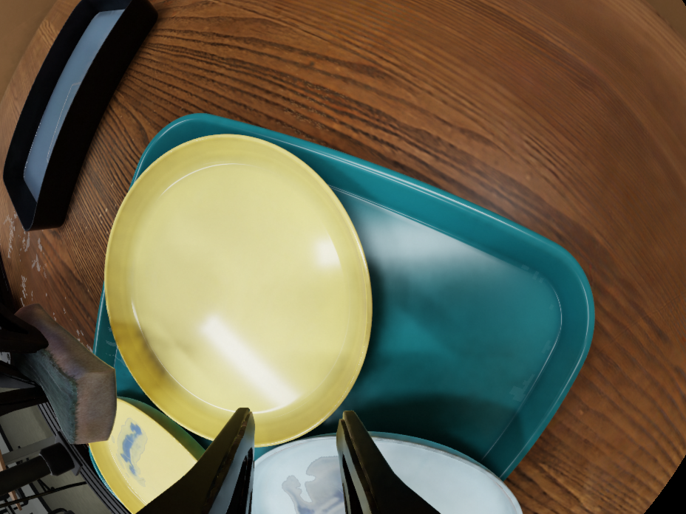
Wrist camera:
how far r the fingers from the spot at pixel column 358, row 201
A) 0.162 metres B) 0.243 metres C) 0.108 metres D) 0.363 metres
C) 0.108 metres
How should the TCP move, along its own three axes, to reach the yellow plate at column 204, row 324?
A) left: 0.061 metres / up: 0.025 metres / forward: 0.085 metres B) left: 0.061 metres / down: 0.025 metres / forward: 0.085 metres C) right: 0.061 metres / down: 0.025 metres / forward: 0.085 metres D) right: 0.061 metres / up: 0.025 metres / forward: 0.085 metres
B) left: 0.061 metres / down: 0.025 metres / forward: 0.085 metres
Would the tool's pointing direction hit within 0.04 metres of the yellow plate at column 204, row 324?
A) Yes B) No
B) No
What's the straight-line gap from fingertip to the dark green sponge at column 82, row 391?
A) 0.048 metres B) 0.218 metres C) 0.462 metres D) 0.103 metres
D) 0.103 metres
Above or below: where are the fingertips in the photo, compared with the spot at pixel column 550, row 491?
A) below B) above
B) above
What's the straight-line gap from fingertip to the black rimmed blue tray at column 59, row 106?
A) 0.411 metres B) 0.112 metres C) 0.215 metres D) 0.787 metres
A) 0.411 metres
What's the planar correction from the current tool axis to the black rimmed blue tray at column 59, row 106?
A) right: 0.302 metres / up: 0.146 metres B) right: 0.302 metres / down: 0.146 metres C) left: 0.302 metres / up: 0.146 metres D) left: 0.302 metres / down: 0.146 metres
C) left: 0.302 metres / up: 0.146 metres
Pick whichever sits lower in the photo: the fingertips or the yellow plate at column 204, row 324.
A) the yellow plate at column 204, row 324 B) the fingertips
B) the fingertips
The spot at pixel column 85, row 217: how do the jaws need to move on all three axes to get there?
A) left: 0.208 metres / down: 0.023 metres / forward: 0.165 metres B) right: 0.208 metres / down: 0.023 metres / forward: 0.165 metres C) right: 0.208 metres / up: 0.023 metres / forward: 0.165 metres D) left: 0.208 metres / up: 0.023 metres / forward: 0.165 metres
D) left: 0.208 metres / up: 0.023 metres / forward: 0.165 metres
